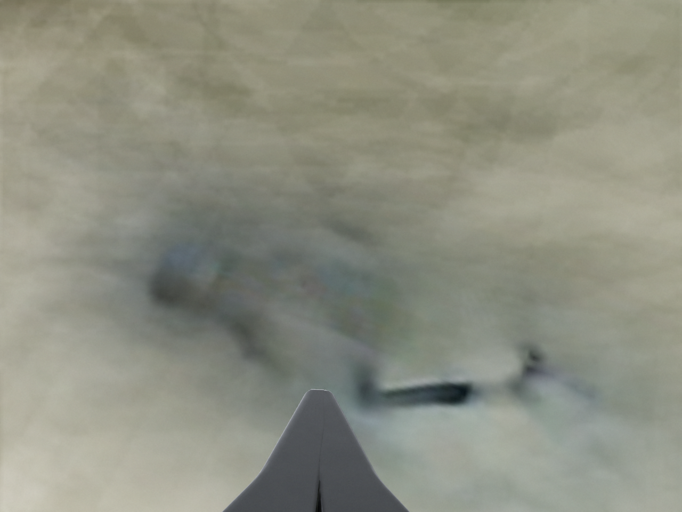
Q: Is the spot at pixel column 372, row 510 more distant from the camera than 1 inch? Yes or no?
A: Yes.
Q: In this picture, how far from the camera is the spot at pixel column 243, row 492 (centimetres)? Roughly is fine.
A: 8 centimetres.
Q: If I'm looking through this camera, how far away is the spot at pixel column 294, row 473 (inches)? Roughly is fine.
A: 3 inches.
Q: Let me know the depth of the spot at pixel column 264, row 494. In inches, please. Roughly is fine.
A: 3 inches.
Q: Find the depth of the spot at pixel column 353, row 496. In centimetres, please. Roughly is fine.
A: 7 centimetres.
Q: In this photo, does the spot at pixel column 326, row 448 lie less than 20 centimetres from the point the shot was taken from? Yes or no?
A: Yes.
